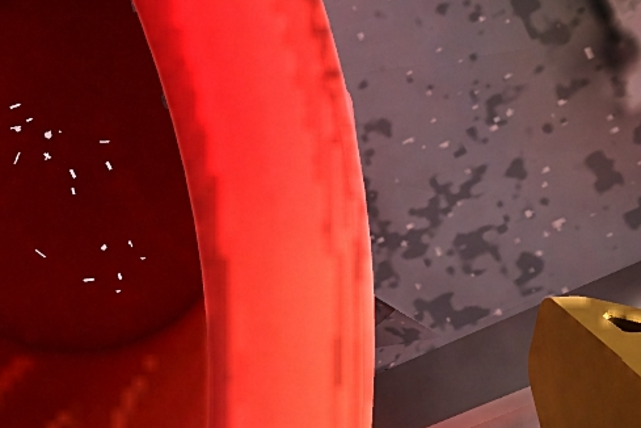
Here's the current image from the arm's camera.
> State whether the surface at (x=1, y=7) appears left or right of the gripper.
Left
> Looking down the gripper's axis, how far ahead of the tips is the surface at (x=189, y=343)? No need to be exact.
18cm
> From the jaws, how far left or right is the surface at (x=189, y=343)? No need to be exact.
3cm to the left
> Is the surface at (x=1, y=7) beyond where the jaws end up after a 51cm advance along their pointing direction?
No
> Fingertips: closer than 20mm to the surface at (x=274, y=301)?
Yes
